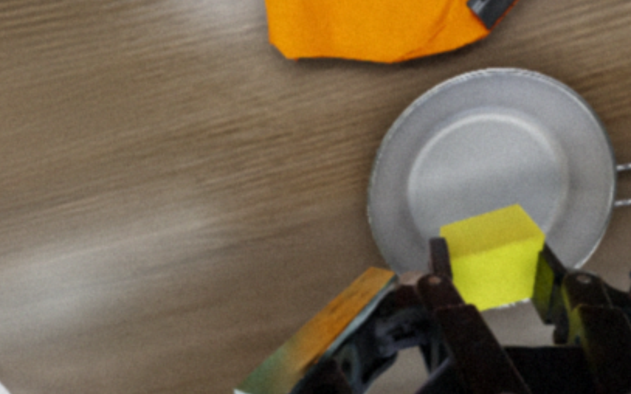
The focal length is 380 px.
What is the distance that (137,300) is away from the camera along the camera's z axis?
297 mm

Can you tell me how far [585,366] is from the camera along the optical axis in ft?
0.233

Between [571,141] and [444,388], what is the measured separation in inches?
6.86

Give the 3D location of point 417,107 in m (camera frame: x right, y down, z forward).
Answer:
(0.055, -0.043, 0.192)

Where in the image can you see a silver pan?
(517, 120)

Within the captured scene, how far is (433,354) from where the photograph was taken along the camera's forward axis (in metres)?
0.098

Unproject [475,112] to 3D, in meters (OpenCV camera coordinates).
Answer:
(0.091, -0.046, 0.203)

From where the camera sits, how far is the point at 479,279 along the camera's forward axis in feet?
0.449

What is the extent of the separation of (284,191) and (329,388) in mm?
175

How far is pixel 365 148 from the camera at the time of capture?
228mm

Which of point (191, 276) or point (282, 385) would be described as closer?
point (282, 385)

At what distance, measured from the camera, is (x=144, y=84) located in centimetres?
25.0

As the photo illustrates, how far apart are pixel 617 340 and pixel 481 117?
15.7cm

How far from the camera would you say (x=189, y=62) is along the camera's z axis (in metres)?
0.240

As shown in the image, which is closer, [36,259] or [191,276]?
[191,276]

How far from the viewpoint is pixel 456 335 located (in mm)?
81

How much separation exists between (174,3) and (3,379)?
31.5 centimetres
